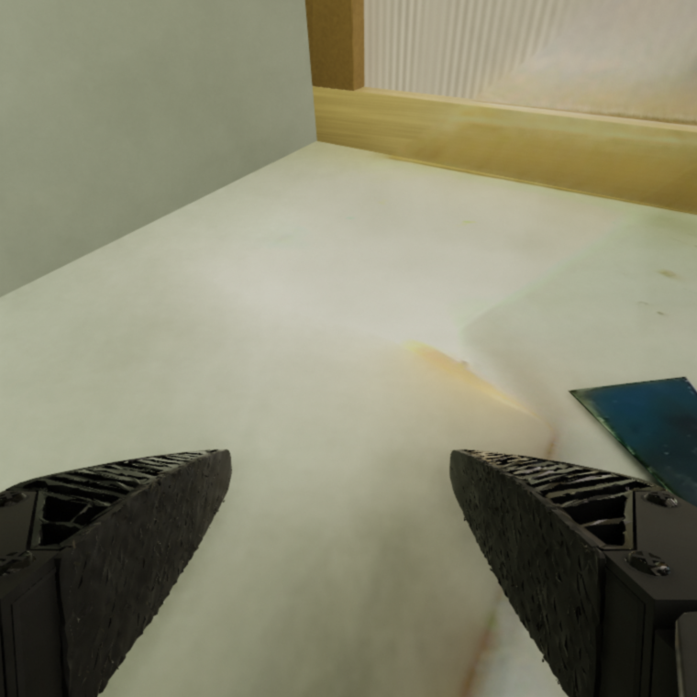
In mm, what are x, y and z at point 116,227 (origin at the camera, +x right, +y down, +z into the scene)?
(-175, -91, 308)

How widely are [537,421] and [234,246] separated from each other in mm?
230

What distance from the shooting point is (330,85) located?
16.20 inches

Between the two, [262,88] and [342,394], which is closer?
[342,394]

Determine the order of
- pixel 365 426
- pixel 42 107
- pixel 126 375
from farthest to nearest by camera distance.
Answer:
pixel 42 107 > pixel 126 375 > pixel 365 426

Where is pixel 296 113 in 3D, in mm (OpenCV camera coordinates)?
(-53, -240, 419)

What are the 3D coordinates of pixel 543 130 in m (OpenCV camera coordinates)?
(0.158, -0.177, 0.333)

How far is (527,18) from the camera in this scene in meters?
0.31

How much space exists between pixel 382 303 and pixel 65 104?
0.23 metres

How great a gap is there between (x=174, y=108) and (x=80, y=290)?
158mm

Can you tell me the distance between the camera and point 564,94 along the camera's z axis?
32.6 centimetres

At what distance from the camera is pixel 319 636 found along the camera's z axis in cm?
12.6

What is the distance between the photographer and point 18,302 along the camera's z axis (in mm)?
258

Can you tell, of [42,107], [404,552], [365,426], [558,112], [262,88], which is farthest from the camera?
[262,88]

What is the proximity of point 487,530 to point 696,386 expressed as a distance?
0.16m

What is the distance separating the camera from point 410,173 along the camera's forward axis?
38.2 centimetres

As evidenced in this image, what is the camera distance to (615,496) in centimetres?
7.4

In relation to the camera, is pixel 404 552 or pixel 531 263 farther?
pixel 531 263

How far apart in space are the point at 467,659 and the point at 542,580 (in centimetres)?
7.1

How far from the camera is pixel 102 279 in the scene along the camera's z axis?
27.3 cm

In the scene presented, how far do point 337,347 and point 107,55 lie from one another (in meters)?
0.24

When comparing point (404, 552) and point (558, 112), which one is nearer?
point (404, 552)

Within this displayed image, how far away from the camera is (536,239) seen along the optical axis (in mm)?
289
